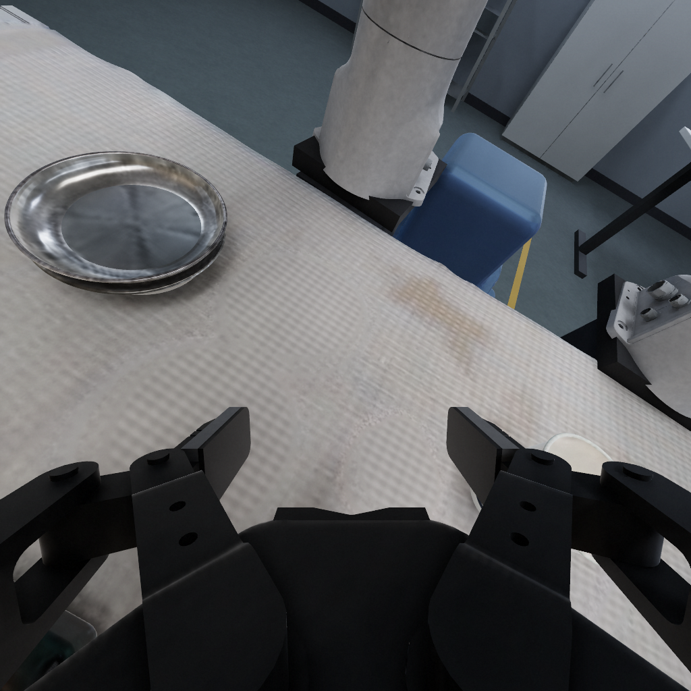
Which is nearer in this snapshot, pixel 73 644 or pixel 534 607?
pixel 534 607

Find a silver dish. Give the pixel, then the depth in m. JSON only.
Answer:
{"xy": [157, 233], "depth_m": 0.222}

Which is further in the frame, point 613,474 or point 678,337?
point 678,337

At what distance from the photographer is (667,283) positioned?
36.0 centimetres

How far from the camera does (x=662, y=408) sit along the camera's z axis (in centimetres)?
35.3

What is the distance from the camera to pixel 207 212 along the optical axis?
0.801 feet

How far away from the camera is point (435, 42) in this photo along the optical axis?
9.61 inches

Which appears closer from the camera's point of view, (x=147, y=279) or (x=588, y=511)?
(x=588, y=511)

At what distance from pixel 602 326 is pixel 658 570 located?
1.516 ft

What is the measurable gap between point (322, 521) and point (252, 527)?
0.044ft

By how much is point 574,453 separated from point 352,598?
0.794ft

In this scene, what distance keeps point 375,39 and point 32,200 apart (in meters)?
0.32

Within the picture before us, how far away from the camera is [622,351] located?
353 mm

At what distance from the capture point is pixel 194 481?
54 mm

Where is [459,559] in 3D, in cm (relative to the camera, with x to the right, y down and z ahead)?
(1.5, 2.8, 3.5)

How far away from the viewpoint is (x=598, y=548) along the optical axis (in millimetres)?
64

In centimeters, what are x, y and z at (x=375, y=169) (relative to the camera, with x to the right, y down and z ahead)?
(3.7, -21.6, 33.3)

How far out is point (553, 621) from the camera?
28 millimetres
